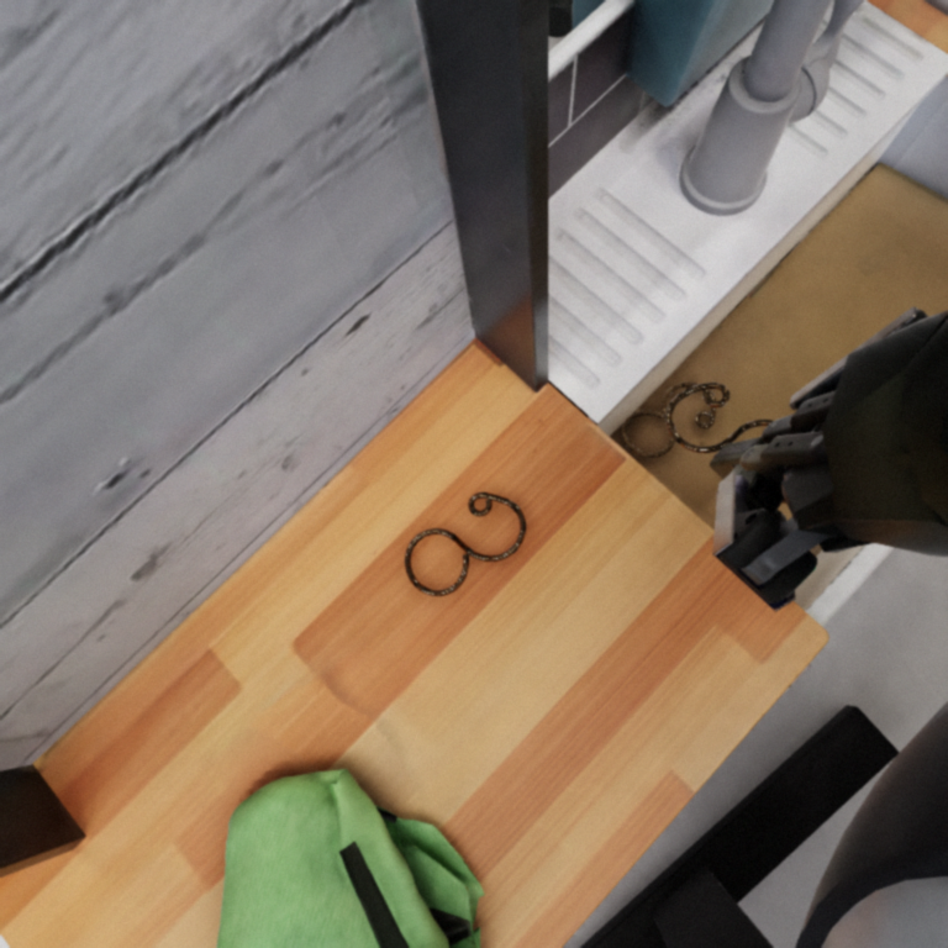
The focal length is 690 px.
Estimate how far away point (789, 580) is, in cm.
24.5
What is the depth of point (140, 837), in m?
0.350
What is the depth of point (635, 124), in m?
0.429
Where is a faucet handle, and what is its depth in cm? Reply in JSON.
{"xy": [820, 52], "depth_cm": 35.9}
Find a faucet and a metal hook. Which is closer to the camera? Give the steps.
Faucet: at (770, 48), depth ≈ 31.7 cm
Metal hook: at (672, 405), depth ≈ 35.9 cm
Compare the depths: 31.7 < 35.9
Closer to the camera: faucet
